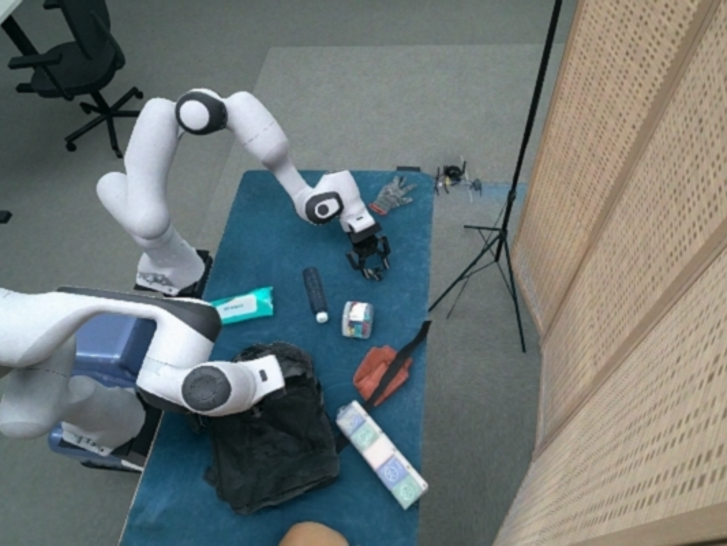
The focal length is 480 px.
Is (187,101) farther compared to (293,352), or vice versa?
(293,352)

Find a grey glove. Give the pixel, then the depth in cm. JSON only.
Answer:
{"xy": [386, 199], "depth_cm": 168.1}

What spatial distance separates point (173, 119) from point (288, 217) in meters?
0.550

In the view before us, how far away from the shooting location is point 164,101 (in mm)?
1222

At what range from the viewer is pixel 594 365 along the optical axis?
1240 mm

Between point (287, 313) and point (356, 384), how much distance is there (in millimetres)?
324

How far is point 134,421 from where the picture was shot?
1.312 metres

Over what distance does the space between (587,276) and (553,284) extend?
368 mm

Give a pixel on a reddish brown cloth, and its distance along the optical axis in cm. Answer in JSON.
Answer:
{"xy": [378, 356], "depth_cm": 137.0}

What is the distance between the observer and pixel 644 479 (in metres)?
0.508

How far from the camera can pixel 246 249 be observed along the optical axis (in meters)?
1.637

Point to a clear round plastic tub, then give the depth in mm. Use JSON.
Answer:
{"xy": [358, 326], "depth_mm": 1340}

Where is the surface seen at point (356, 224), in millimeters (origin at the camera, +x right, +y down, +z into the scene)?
(-19, -138, 1362)

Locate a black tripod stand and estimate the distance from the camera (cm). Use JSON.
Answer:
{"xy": [544, 59], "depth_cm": 138.7}

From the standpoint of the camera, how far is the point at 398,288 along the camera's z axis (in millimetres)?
1491

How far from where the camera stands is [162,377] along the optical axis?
761mm

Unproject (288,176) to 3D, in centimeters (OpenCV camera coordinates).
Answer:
(-21.9, -28.2, 141.2)

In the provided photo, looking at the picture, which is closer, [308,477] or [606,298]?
[308,477]

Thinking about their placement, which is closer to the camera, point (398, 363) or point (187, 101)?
point (187, 101)

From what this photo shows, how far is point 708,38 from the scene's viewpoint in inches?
33.64

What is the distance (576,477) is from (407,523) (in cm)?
44.9
